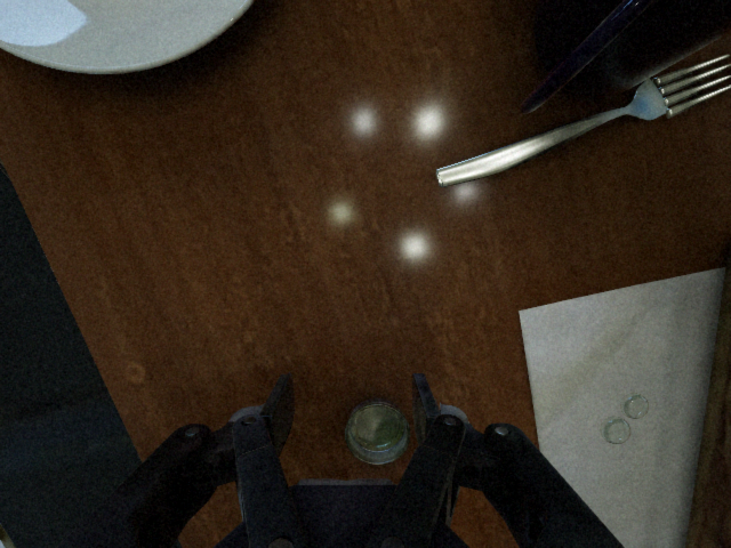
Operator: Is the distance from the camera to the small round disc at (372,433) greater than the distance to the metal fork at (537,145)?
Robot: yes
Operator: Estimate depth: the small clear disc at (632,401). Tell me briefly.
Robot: The small clear disc at (632,401) is at a depth of 20.7 cm.
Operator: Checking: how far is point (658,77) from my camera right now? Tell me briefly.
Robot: The z-distance from the camera to point (658,77) is 18.9 cm.
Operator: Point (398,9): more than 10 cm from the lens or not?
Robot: yes
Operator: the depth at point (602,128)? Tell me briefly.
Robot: The depth of point (602,128) is 19.5 cm.
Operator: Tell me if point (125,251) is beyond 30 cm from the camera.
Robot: no
